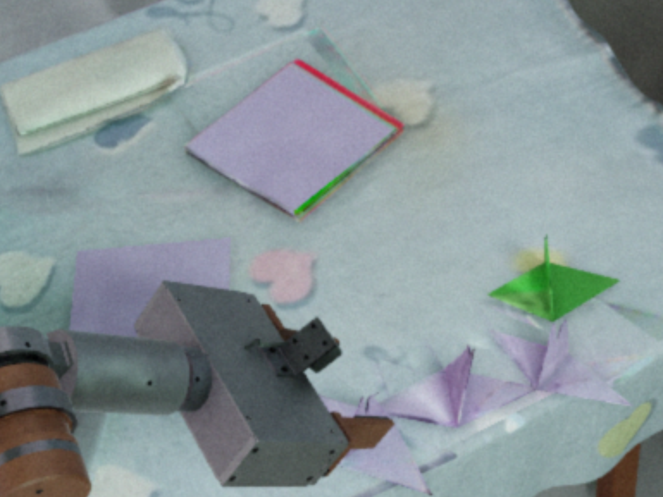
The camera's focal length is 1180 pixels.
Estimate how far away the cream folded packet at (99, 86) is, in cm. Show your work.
Actual size ≈ 19.4 cm
Endpoints: (13, 119), (184, 54)
Size in the image = √((184 - 13)² + (119 - 54)²) = 183 px
Depth = focal length × actual size / size in the image = 1180 × 19.4 / 183 = 125.1 cm
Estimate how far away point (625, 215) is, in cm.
109.5
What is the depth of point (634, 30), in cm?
160.1
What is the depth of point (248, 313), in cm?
82.2
